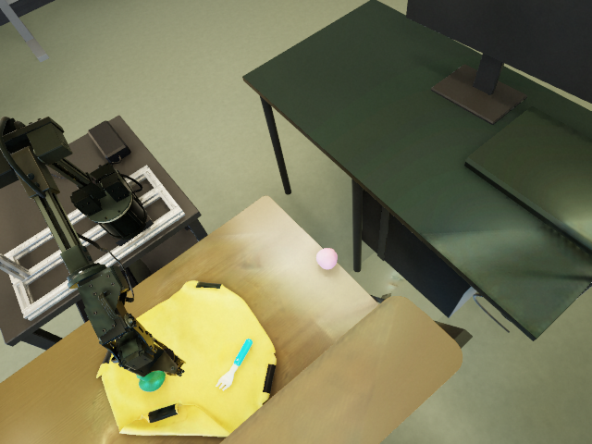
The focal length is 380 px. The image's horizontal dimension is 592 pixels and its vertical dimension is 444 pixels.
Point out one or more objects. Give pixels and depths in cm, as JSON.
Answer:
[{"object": "dark rectangular slab", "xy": [525, 175], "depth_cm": 89.3}, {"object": "fork", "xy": [227, 377], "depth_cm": 67.4}, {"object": "pink rounded toy", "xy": [328, 256], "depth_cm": 74.1}, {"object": "power supply brick", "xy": [104, 137], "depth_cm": 102.4}]

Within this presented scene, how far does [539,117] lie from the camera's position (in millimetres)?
980

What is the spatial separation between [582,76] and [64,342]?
121.5 centimetres

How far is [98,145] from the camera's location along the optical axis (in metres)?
1.011

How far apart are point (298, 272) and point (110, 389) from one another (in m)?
0.405

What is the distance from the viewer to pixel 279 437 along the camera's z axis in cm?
51.0

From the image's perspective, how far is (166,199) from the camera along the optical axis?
35.58 inches

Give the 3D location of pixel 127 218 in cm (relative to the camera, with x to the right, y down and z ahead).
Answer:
(-34.9, -0.7, 79.5)

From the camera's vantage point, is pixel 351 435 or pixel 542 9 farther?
pixel 542 9

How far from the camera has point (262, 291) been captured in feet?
2.507

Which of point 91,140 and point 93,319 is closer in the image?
point 93,319

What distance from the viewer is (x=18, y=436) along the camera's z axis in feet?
2.226

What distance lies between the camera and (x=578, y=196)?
33.28 inches

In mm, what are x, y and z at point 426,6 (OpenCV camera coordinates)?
(352, -582, 1034)

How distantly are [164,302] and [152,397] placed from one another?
0.178 meters

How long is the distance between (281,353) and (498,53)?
0.881 meters

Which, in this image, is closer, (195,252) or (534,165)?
(195,252)

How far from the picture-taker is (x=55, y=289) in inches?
31.75
